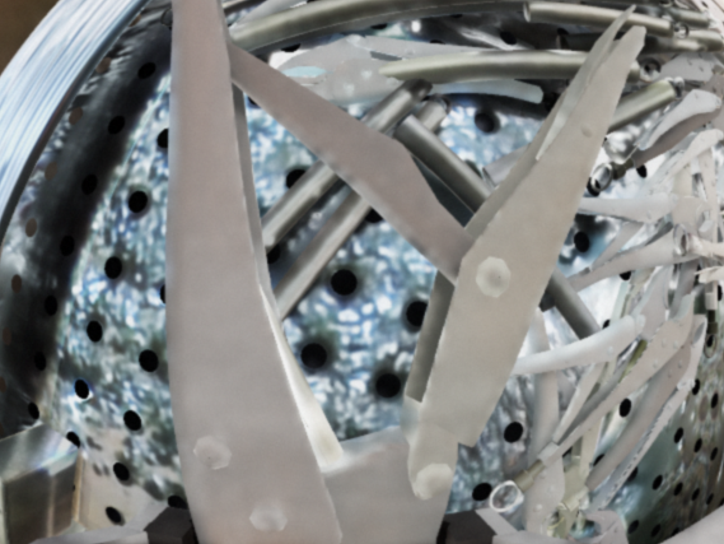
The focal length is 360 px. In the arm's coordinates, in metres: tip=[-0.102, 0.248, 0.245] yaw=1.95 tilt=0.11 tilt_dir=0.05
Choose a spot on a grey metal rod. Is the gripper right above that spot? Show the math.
Grey metal rod: pixel (454, 71)
Going straight down, the gripper lands at: (333, 399)
Gap right in the image ~ 0.081 m
Gap up in the image ~ 0.214 m
Image right, in the arm's axes = (cos(yaw), sin(yaw)) = (cos(1.95), sin(1.95)) = (-0.370, 0.929)
Image up, in the arm's axes = (-sin(yaw), cos(yaw)) = (-0.929, -0.370)
Move = gap right * image right + gap up * image up = 0.081 * (-0.370, 0.929) + 0.214 * (-0.929, -0.370) = (-0.229, -0.004) m
Target = tip + move = (-0.102, 0.248) + (-0.229, -0.004) = (-0.331, 0.244) m
Distance to move = sqrt((-0.229)**2 + (-0.004)**2) = 0.229 m
Lined up (within 0.02 m)? 0.229 >= 0.02, so no
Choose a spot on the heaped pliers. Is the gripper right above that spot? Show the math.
Heaped pliers: pixel (644, 210)
Going straight down, the gripper lands at: (333, 399)
Gap right in the image ~ 0.234 m
Gap up in the image ~ 0.134 m
Image right, in the arm's axes = (cos(yaw), sin(yaw)) = (cos(1.95), sin(1.95)) = (-0.370, 0.929)
Image up, in the arm's axes = (-sin(yaw), cos(yaw)) = (-0.929, -0.370)
Move = gap right * image right + gap up * image up = 0.234 * (-0.370, 0.929) + 0.134 * (-0.929, -0.370) = (-0.211, 0.168) m
Target = tip + move = (-0.102, 0.248) + (-0.211, 0.168) = (-0.313, 0.416) m
Distance to move = sqrt((-0.211)**2 + 0.168**2) = 0.270 m
Lined up (within 0.02 m)? 0.270 >= 0.02, so no
